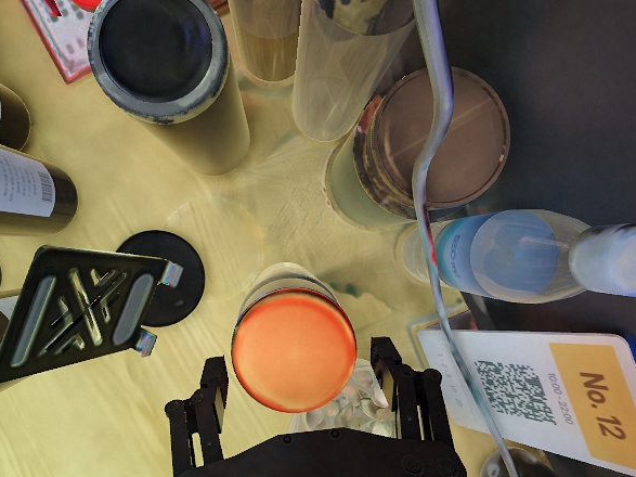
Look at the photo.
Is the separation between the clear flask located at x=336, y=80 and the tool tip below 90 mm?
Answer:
No.
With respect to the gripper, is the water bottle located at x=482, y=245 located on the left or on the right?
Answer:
Right.
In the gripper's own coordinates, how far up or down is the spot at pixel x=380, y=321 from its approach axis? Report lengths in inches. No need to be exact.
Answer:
Down: 4 in.
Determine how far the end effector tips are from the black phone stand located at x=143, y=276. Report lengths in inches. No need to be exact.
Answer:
5 in.
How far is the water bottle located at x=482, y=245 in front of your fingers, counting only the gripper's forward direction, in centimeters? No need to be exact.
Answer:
6 cm.
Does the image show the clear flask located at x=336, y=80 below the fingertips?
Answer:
No.
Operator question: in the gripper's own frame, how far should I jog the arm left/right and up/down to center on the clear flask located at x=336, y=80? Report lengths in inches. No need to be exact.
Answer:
Right: 1 in, up: 5 in.
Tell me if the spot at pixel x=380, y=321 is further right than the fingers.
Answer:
Yes.
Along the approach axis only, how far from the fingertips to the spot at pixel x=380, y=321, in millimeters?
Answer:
160 mm.
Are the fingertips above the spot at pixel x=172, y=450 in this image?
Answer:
Yes.
